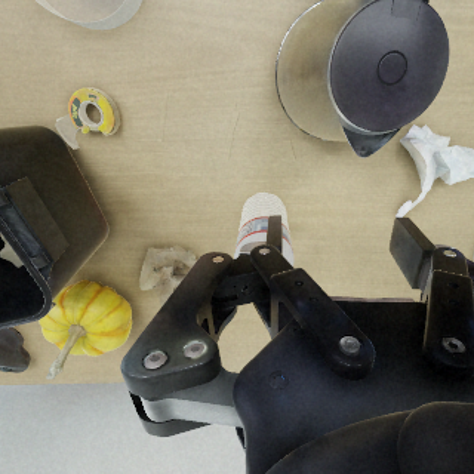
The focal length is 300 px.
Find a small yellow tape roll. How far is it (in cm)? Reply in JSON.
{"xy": [101, 98], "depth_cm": 34.8}
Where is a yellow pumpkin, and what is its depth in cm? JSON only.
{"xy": [79, 325], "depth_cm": 44.5}
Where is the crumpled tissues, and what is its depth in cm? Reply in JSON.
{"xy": [464, 160], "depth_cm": 37.1}
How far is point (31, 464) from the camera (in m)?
0.55
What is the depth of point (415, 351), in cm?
7.9
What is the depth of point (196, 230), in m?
0.45
